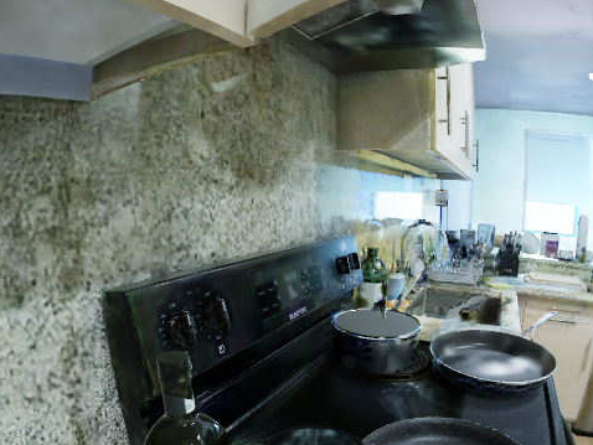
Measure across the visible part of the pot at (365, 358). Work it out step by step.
Real size ≈ 20.1 cm
Edge pixels: (332, 345), (418, 353)
Size in the image = √((418 - 332)² + (353 - 345)²) = 86 px
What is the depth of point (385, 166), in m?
1.504
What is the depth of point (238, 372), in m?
0.661
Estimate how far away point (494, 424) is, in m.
0.638
